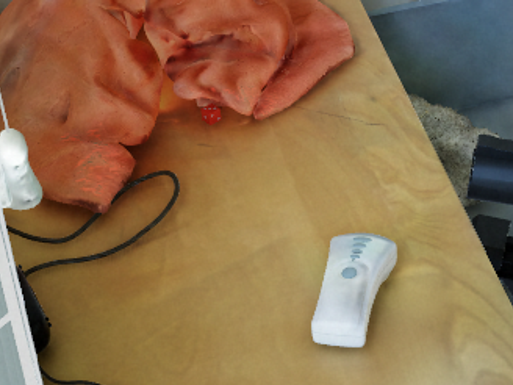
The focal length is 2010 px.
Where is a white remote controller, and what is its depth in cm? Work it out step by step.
Position in the image: (341, 315)
Opposite edges: (322, 282), (375, 295)
Size in the image = √((375 - 322)² + (295 - 282)²) = 55 px
Real size ≈ 4.8 cm
Depth = focal length · real size / size in the image = 2010 · 4.8 / 55 = 175.4 cm
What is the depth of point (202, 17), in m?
2.03
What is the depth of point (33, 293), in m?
1.81
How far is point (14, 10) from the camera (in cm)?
202.7
